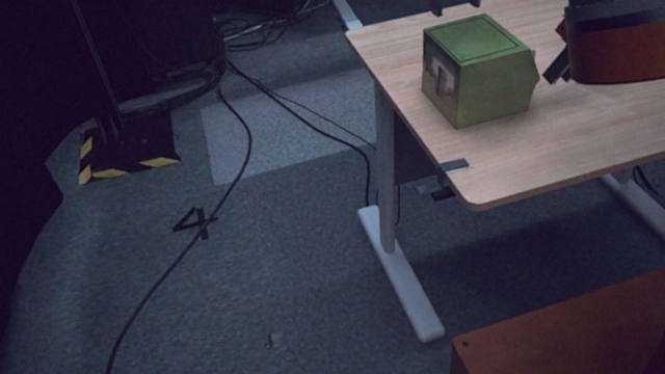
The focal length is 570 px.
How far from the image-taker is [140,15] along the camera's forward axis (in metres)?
2.137

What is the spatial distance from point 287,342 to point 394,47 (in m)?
0.747

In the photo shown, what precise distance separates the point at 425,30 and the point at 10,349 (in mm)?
1286

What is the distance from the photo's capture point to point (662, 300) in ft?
3.593

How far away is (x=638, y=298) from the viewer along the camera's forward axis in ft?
3.619

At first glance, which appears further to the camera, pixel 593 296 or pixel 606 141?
pixel 593 296

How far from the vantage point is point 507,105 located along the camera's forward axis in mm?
965

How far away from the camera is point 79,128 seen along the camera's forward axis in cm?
216.1

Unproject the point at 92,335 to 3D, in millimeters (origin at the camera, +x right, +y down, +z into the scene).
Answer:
(-617, 381, 1458)

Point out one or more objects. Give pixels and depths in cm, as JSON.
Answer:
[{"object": "green box", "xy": [460, 51], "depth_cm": 91.3}]

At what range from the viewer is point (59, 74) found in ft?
6.715

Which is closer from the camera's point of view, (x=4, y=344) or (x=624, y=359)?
(x=624, y=359)

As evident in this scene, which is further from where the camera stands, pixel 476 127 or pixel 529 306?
pixel 529 306

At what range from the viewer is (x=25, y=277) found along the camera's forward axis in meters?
1.622

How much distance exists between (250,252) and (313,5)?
159.3cm

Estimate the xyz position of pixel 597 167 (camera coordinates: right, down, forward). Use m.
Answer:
(0.408, -0.030, 0.869)

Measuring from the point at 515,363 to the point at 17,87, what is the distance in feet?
5.813

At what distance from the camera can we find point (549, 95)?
3.347 ft
